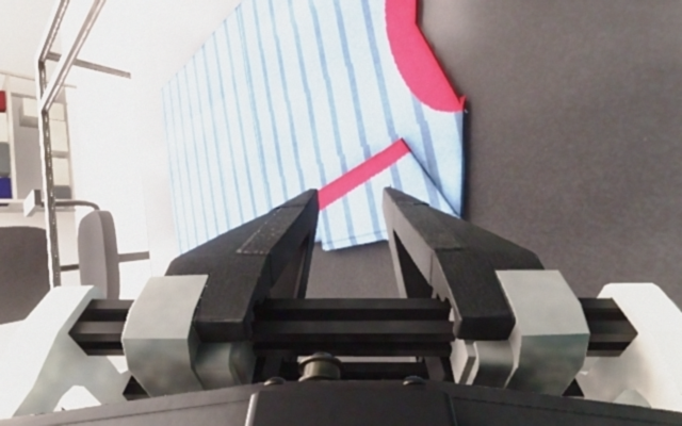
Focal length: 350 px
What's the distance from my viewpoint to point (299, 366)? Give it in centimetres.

I'd say 6.9 centimetres.

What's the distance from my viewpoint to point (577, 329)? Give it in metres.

I'd say 0.066 metres.

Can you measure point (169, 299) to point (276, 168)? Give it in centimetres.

Approximately 29.2 centimetres.

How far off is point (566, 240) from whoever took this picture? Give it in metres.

Around 0.199 metres.

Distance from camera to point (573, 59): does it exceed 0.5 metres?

nope

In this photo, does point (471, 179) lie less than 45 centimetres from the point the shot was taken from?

yep

